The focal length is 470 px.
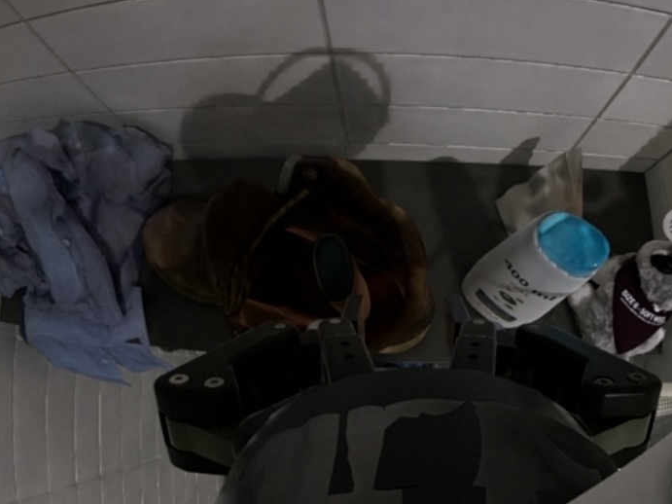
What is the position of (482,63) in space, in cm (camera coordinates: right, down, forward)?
(10.4, -13.5, 30.8)

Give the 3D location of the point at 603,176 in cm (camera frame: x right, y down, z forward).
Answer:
(29.4, -8.2, 45.7)

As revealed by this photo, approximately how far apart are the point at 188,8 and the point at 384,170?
0.894 feet

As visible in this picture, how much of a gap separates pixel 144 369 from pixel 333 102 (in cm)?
38.4

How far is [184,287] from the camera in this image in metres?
0.456

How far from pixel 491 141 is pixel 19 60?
0.443 meters

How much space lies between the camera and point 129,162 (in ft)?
1.440

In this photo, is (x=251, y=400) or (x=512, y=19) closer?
(x=251, y=400)

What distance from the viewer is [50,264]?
1.302ft

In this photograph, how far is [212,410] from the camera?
4.39 inches

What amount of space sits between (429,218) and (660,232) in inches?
10.14

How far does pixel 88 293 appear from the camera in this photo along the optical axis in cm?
41.1

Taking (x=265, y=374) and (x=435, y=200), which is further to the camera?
(x=435, y=200)

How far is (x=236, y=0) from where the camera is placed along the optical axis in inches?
10.36

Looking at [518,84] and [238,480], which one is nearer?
[238,480]

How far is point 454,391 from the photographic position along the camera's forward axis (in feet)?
0.212

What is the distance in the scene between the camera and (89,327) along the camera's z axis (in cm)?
47.7
